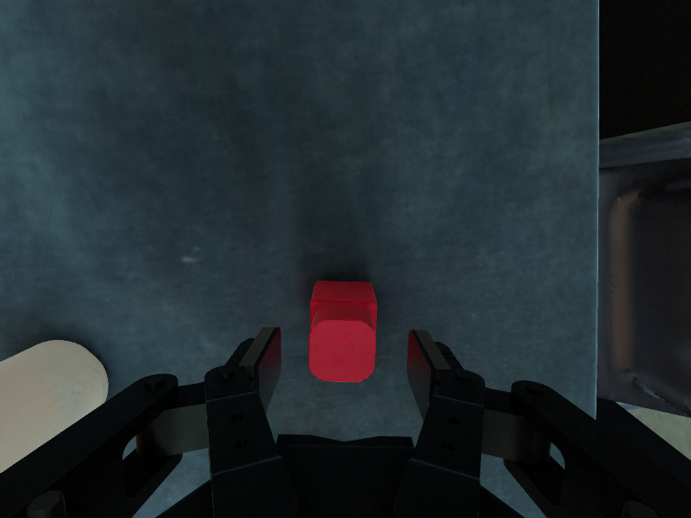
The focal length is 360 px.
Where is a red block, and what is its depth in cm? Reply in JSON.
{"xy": [329, 333], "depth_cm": 15.0}
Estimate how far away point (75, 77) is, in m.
0.185
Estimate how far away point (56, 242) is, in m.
0.201
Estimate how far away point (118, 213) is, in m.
0.198
